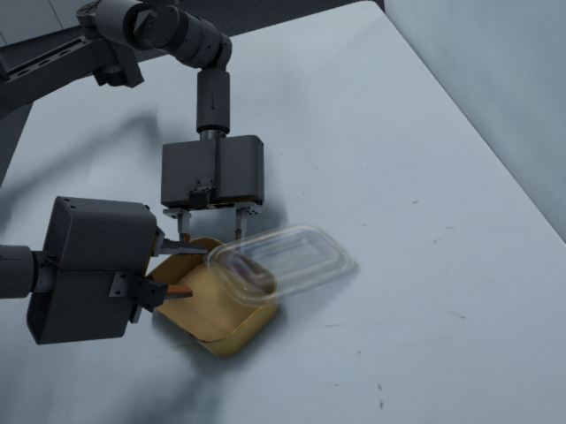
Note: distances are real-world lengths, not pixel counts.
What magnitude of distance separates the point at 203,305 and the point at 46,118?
28.29 inches

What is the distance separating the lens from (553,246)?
677mm

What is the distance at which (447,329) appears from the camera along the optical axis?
624 millimetres

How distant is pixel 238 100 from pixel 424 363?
0.67 metres

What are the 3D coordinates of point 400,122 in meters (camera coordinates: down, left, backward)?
(-0.144, -0.188, -0.934)

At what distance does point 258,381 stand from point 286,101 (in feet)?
1.91

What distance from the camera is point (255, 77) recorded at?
1162 mm

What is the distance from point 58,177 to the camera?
1.04 m

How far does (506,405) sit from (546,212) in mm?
265

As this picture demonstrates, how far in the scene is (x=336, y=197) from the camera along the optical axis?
0.83m

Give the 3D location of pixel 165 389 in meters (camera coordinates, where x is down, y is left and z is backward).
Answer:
(0.197, 0.130, -0.645)

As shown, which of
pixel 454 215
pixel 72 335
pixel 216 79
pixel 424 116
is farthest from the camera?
pixel 424 116

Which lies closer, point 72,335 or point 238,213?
point 72,335

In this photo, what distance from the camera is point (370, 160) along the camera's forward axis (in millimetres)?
875

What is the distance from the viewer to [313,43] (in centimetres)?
121.8

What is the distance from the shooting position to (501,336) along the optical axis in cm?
60.2

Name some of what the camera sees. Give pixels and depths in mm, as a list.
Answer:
- clear takeout box lid (291,261): 704 mm

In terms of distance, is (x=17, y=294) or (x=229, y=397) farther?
(x=229, y=397)
